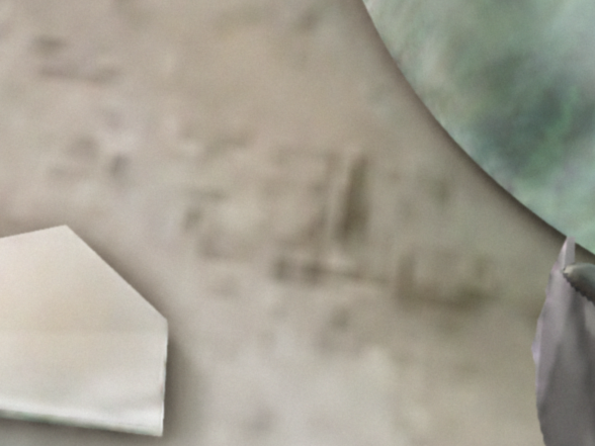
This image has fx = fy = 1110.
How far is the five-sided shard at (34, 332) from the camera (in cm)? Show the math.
Physical span ≈ 4.3 cm
Edges: (25, 420), (47, 228)
Apparent span = √((47 - 25)² + (420 - 228)²) = 193 px
Distance from the camera = focal length · physical span / apparent span = 1110 · 4.3 / 193 = 24.7 cm
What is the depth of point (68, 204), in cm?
26.3
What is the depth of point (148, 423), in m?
0.232
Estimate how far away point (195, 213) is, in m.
0.261
